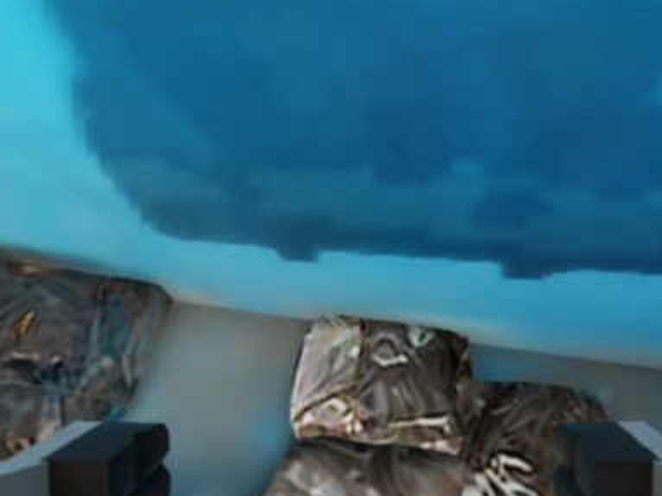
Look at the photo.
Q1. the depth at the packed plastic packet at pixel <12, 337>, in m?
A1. 0.23 m

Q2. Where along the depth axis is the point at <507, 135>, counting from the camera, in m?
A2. 0.11 m

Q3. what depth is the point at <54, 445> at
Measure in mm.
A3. 78 mm

